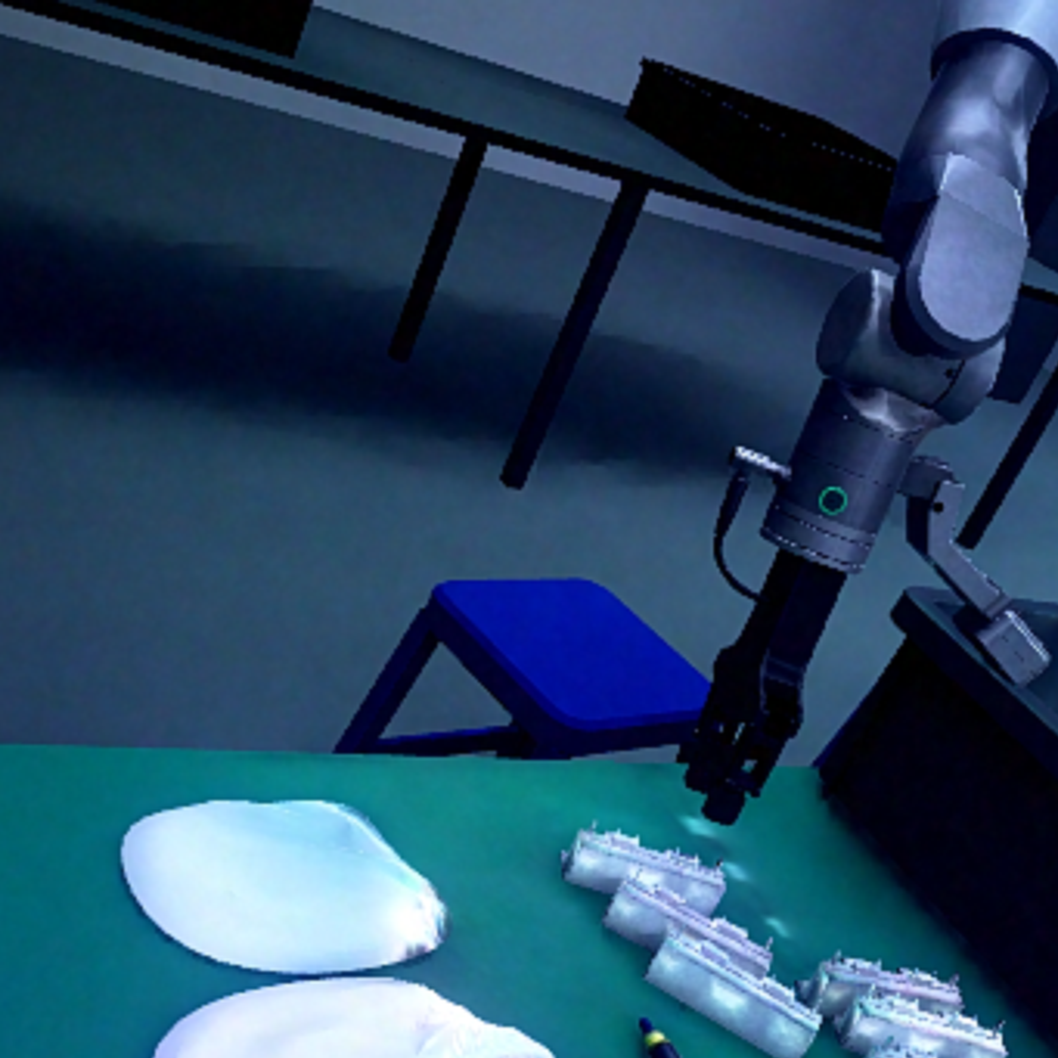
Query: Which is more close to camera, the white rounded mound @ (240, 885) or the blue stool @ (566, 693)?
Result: The white rounded mound is closest.
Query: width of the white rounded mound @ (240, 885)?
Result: About 0.157 meters, judging by the image.
